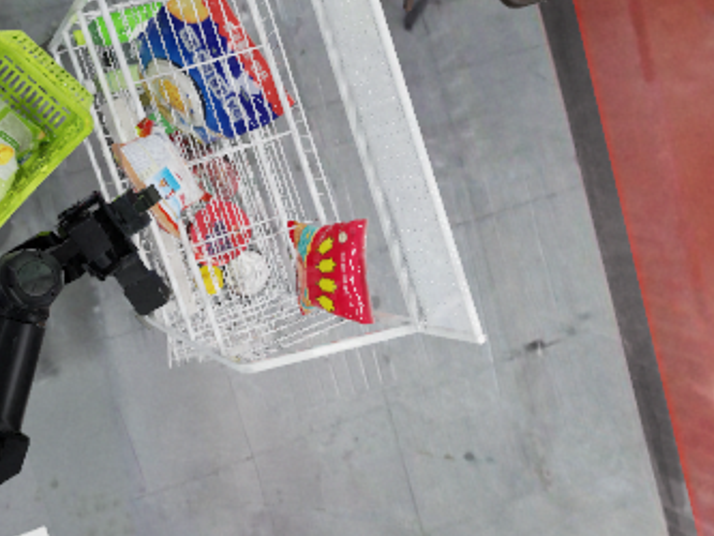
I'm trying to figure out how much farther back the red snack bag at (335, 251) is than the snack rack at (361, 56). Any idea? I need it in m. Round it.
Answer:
0.3 m
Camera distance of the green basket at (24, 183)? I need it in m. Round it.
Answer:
2.1 m
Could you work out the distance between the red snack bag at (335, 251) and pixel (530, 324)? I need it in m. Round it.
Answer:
1.4 m
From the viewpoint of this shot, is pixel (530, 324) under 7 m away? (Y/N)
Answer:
Y
